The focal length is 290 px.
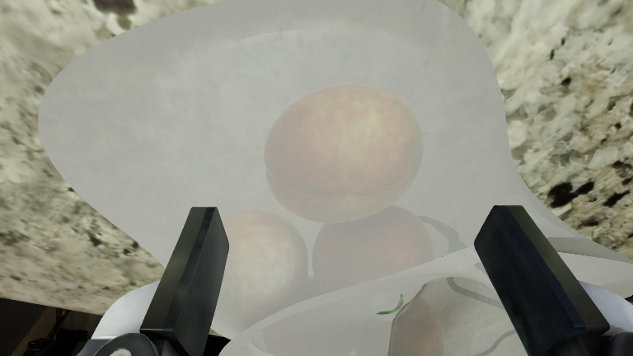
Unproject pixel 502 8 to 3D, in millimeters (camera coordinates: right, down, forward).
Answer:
(79, -72, 123)

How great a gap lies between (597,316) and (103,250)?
24.9 cm

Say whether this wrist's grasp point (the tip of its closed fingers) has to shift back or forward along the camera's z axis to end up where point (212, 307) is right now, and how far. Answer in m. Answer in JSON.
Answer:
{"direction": "back", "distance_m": 0.023}

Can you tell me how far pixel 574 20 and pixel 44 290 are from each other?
1.211 feet

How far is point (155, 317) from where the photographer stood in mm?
62

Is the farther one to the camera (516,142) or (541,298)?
(516,142)

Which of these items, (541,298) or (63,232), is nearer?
(541,298)

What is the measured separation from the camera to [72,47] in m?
0.124

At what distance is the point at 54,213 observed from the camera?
17.7cm

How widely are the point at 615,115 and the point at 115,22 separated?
0.817 ft

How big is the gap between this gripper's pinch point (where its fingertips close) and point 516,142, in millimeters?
119

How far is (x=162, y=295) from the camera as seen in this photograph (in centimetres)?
6.6

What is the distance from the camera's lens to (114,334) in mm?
63

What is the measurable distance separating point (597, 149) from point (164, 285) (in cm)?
22.8

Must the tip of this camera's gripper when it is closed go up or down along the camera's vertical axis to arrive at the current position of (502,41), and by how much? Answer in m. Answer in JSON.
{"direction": "up", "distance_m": 0.069}

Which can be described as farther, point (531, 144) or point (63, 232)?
point (63, 232)

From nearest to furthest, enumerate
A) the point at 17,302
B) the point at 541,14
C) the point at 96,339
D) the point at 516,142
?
the point at 96,339
the point at 541,14
the point at 516,142
the point at 17,302

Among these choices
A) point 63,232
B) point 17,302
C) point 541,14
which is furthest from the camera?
point 17,302

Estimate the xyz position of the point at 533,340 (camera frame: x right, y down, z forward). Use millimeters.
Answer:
(55, 41, 73)

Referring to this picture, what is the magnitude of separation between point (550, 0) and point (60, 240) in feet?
0.983

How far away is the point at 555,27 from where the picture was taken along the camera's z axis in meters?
0.129

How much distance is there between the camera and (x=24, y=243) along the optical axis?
0.627ft

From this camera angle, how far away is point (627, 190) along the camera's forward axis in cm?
19.0

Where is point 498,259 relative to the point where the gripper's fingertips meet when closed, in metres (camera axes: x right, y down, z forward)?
(0.042, 0.018, -0.018)

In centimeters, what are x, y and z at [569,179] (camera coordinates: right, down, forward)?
(15.9, 0.1, 18.2)

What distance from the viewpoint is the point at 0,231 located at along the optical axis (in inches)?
7.24

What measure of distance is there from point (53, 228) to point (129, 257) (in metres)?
0.048
